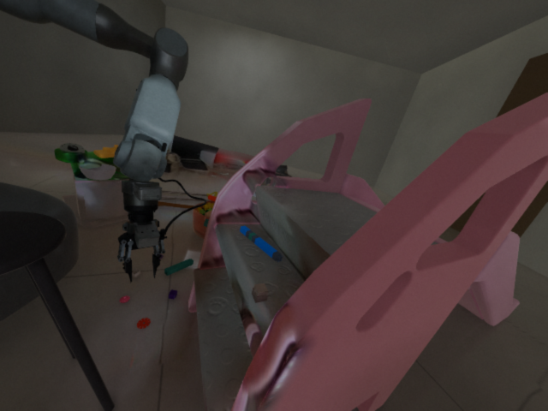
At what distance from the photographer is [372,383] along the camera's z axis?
36.0 cm

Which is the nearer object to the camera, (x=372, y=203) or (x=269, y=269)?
(x=269, y=269)

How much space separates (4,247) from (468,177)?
51.2 centimetres

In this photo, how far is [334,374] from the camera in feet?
0.830

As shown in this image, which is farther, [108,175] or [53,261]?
[108,175]

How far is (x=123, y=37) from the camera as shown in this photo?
0.506 meters

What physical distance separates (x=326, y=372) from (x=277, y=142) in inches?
18.58

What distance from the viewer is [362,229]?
208 millimetres

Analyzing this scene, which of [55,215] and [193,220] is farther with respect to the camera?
[193,220]

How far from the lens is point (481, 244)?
0.316m

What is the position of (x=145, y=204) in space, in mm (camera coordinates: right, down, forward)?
(-300, -3, 441)

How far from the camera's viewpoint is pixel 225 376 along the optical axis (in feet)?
1.116

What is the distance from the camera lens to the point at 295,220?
35.9cm

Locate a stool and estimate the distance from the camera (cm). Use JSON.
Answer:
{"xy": [38, 241], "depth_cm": 24.0}

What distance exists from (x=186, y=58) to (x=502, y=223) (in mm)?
797

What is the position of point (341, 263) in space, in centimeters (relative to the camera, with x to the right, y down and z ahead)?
(7.0, 6.0, 19.7)

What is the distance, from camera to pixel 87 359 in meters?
0.326

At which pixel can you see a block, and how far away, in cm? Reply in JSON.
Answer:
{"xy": [262, 290], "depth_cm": 31.4}

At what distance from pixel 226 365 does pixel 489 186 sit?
0.484m
